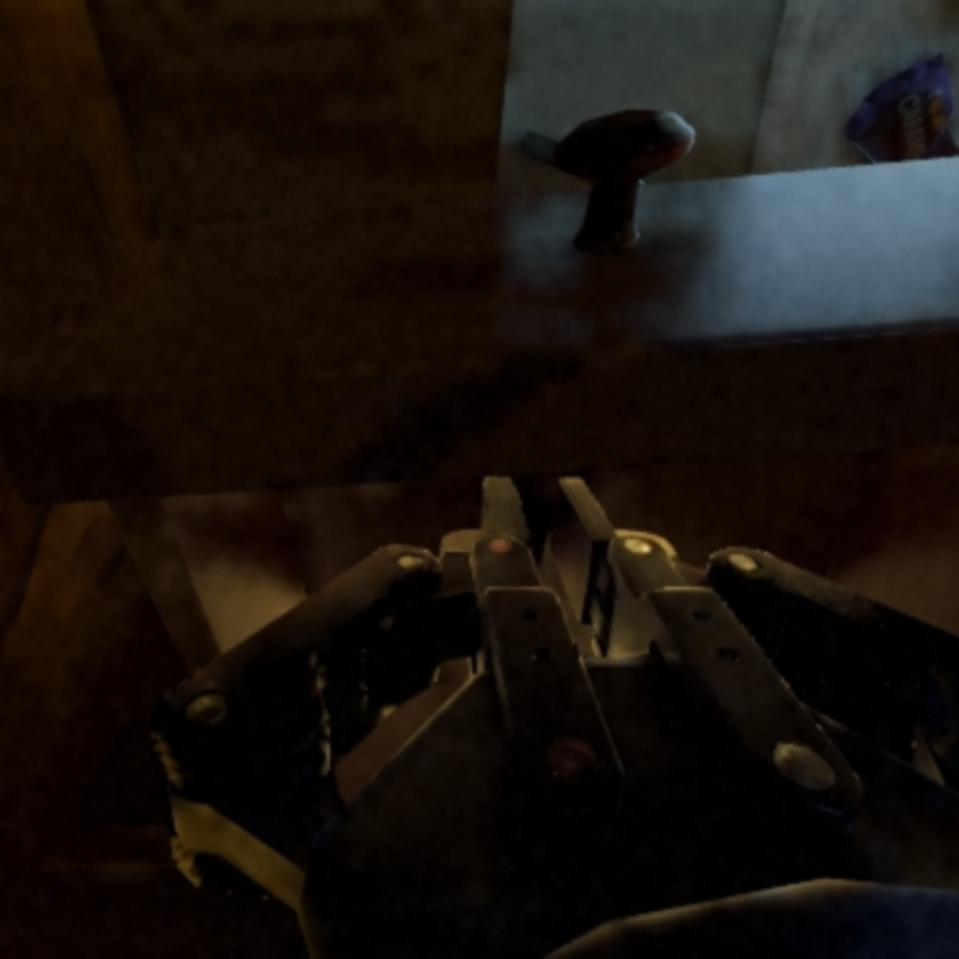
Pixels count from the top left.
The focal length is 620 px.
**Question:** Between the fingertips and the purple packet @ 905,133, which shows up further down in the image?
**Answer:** the fingertips

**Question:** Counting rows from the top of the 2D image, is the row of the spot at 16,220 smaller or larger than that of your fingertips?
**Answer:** smaller

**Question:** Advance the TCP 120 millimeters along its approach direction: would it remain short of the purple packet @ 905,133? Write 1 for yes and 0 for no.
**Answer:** 1

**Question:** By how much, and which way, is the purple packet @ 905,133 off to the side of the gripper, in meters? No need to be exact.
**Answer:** 0.23 meters right

